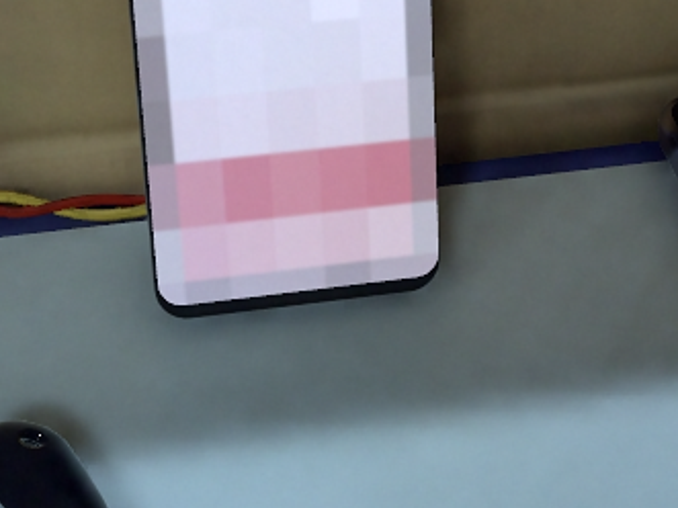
Could you check if the standing phone at (x=259, y=152) is closer to the camera than 1200 mm? Yes.
Could you check if pixel (x=617, y=119) is closer to the camera than 400 mm? No.
Could you check if pixel (x=355, y=144) is closer to the camera than 300 mm? No.
Could you check if pixel (x=664, y=33) is closer to the camera than 300 mm? No.
